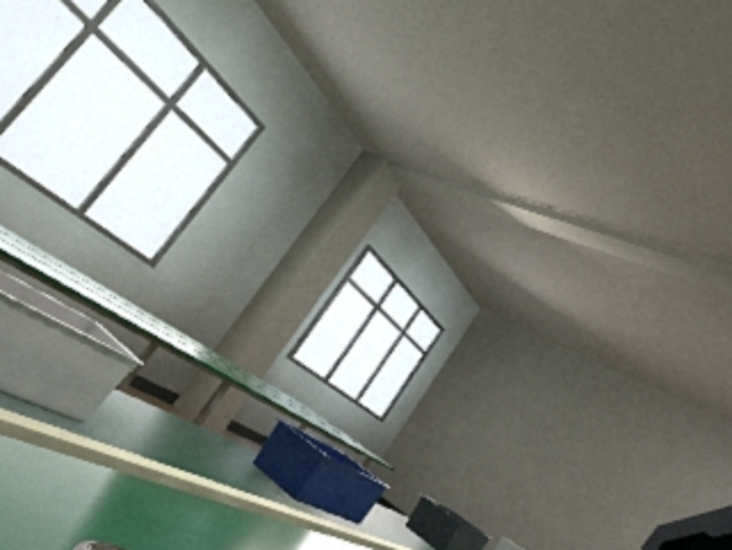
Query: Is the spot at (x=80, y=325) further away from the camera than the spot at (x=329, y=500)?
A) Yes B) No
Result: B)
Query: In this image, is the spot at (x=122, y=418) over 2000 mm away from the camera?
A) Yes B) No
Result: B)
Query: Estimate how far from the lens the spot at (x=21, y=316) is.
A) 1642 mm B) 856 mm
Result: B)
